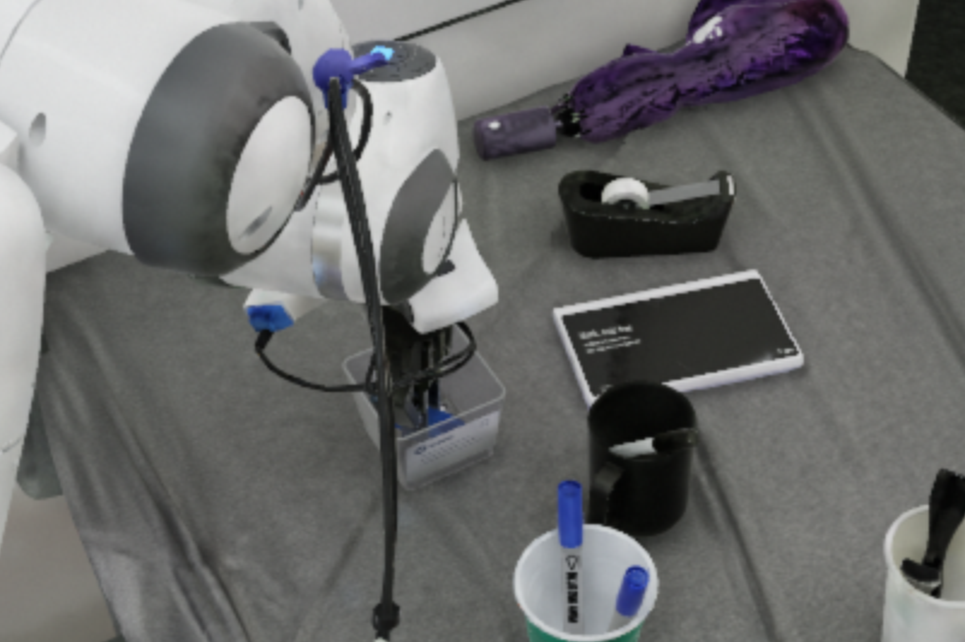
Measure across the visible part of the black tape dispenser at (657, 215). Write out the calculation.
Real size ≈ 14.9 cm
Edge pixels: (563, 215), (728, 215)
Size in the image = 728 - 563 = 165 px
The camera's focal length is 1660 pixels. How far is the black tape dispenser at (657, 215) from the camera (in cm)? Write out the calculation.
Depth = focal length × real size / size in the image = 1660 × 14.9 / 165 = 149.9 cm
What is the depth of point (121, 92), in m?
0.648
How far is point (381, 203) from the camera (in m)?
1.045
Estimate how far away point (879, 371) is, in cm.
143.1
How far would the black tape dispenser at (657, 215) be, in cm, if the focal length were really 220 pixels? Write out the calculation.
Depth = focal length × real size / size in the image = 220 × 14.9 / 165 = 19.9 cm
